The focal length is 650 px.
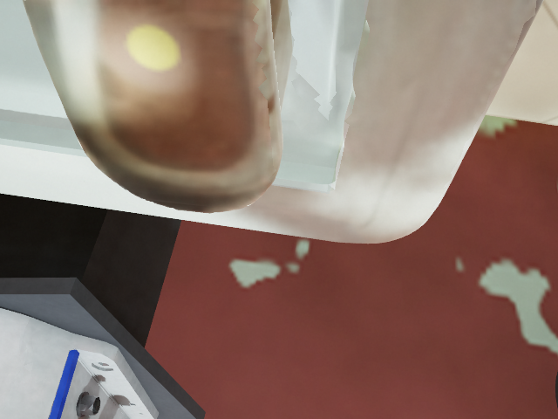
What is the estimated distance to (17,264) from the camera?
515 millimetres

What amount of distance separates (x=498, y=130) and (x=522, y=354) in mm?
555

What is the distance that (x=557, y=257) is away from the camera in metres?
1.299

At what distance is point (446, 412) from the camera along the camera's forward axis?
3.620 feet

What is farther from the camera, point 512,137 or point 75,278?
point 512,137

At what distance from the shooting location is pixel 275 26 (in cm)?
19.0

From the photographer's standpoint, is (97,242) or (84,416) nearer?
(84,416)

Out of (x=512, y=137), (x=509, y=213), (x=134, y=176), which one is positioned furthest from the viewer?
(x=512, y=137)

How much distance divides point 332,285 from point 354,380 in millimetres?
189

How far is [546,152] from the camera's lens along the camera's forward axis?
146.2 cm

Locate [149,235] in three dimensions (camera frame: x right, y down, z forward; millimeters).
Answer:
(-116, 23, 589)

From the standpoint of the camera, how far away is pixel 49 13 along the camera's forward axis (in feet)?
0.543

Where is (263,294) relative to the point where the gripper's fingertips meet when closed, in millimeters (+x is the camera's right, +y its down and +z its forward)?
(-20, 152, 1129)

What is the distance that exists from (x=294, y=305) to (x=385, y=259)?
0.689 feet

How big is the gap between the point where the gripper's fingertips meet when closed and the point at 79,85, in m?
0.113

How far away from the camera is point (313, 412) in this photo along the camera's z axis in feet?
3.586

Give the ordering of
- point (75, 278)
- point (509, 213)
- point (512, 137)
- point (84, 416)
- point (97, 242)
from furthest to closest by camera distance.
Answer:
point (512, 137)
point (509, 213)
point (97, 242)
point (84, 416)
point (75, 278)

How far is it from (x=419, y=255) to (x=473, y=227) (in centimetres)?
14.1

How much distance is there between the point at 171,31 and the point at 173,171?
0.181 ft

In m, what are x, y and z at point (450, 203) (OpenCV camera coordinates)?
(0.361, -0.012, 1.363)

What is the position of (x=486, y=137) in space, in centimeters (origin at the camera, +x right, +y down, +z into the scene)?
(47.5, -16.5, 147.9)

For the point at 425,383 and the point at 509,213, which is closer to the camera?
the point at 425,383

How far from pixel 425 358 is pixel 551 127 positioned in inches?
27.10

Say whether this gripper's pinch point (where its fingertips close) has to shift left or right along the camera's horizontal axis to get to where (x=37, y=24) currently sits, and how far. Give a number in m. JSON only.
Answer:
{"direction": "left", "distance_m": 0.054}

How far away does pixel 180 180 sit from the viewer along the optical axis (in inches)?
8.31

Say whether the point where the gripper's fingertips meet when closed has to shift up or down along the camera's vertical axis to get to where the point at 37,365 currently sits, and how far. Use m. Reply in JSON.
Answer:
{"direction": "down", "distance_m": 0.095}

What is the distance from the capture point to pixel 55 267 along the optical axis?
0.502m
